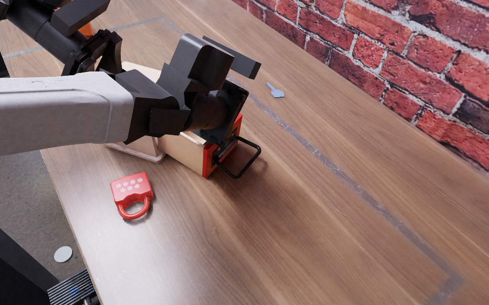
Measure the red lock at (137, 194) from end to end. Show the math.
True size ≈ 6.4 cm
Edge pixels: (115, 202), (151, 190)
Size in the image = √((151 - 115)² + (202 - 190)²) = 38 px
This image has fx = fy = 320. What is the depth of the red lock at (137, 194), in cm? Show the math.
Depth = focal length · true size / size in the image = 320 · 6.4 / 38 = 53.9 cm
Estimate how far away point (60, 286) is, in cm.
96.4
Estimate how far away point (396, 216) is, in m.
0.59
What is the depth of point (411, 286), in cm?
50.2
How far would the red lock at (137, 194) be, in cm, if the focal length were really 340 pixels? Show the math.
Depth = focal length · true size / size in the image = 340 · 6.4 / 38 = 57.3 cm
